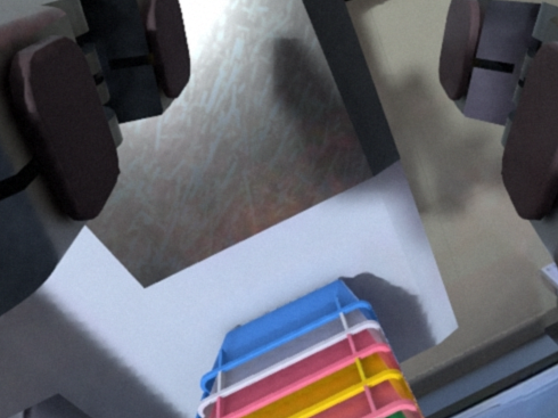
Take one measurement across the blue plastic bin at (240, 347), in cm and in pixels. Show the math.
Real size ≈ 16.7 cm
Edges: (214, 363), (361, 300)
Size in the image = √((361 - 214)² + (363 - 300)²) = 160 px
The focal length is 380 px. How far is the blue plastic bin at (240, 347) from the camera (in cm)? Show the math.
Depth = focal length × real size / size in the image = 380 × 16.7 / 160 = 39.7 cm
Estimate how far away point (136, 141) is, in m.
0.326
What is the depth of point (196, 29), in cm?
30.0
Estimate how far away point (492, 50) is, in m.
0.103
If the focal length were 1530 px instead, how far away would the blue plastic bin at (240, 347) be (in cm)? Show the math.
Depth = focal length × real size / size in the image = 1530 × 16.7 / 160 = 159.7 cm
